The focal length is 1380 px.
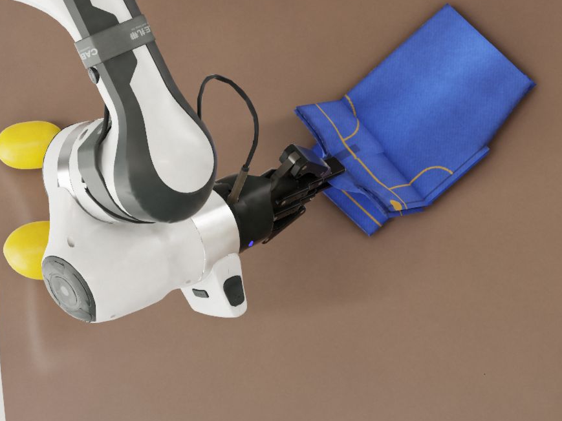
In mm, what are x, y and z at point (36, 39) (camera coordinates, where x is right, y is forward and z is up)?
(-300, 1696, 210)

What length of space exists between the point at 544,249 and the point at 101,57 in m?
0.550

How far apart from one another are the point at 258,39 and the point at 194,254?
41.4 cm

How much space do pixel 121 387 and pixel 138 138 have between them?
47.1 cm

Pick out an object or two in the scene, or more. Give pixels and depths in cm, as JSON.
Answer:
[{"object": "blue denim garment", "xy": [461, 105], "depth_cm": 150.0}]

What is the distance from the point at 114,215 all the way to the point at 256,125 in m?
0.170

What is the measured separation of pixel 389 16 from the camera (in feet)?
5.160

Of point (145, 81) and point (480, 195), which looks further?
point (480, 195)

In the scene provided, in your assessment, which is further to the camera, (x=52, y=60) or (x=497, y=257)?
(x=52, y=60)

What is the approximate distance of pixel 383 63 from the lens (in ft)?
5.047

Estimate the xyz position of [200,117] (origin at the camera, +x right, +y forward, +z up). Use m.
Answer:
(-0.070, 1.204, 0.081)

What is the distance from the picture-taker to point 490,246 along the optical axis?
1470 mm

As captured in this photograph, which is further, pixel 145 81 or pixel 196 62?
pixel 196 62

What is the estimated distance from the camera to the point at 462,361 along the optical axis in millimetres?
1446

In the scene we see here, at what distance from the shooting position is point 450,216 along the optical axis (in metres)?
1.491

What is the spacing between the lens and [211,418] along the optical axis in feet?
4.943

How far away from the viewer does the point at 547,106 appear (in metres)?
1.493

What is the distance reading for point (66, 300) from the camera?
1.239 metres
